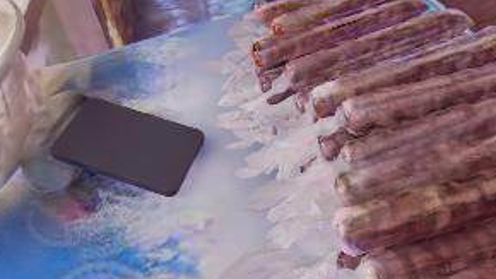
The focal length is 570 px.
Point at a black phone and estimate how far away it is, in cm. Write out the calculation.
Location: (132, 139)
Opposite edges: (68, 124), (191, 165)
Size in pixels = sqrt((191 - 68)^2 + (165 - 124)^2) = 130 px
Actual size ≈ 11.5 cm
Distance = focal length * actual size / size in pixels = 570 * 11.5 / 130 = 50.4 cm
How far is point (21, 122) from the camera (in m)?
0.517
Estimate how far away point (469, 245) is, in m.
0.241
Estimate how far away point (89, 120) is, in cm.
49.7
